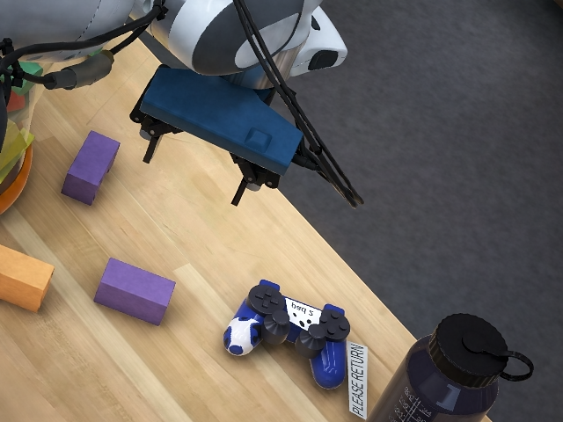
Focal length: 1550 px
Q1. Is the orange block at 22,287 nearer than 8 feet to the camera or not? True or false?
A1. true

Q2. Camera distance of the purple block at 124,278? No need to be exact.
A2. 5 feet

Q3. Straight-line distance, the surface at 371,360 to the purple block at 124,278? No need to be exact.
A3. 1 foot

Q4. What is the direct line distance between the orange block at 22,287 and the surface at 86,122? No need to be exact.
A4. 1 foot

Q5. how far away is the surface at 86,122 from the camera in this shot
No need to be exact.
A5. 6 feet

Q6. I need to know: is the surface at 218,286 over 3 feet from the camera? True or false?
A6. true

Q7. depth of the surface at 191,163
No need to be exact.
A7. 6 feet

